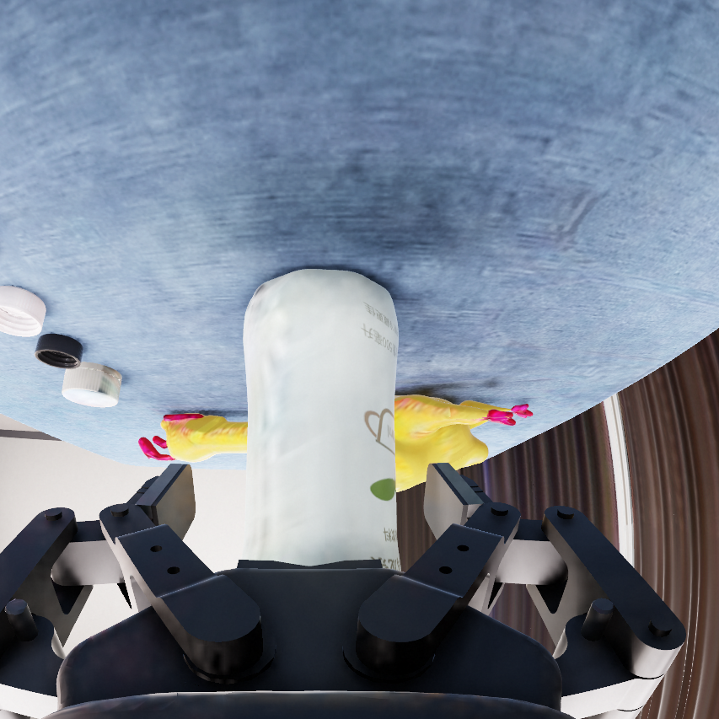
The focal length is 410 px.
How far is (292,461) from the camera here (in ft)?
0.412

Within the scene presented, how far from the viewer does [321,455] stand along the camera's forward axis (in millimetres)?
126

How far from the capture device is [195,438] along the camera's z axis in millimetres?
303

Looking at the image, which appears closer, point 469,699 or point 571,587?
point 469,699

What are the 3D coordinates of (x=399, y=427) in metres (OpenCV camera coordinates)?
(0.027, 0.045, 0.273)

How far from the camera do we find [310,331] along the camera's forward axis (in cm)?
14.0

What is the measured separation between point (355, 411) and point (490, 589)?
7.2 centimetres

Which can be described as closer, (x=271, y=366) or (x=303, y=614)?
(x=303, y=614)

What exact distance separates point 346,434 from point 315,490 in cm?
2.0

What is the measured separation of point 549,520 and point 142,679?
9.7cm

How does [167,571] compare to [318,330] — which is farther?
[318,330]

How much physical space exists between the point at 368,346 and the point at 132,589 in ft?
0.351

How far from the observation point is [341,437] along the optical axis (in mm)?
130

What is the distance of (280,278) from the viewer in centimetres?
15.3

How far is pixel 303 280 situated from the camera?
0.147 m

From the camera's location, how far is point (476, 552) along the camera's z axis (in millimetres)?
73

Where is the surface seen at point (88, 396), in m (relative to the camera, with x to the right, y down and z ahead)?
(-0.173, 0.021, 0.223)
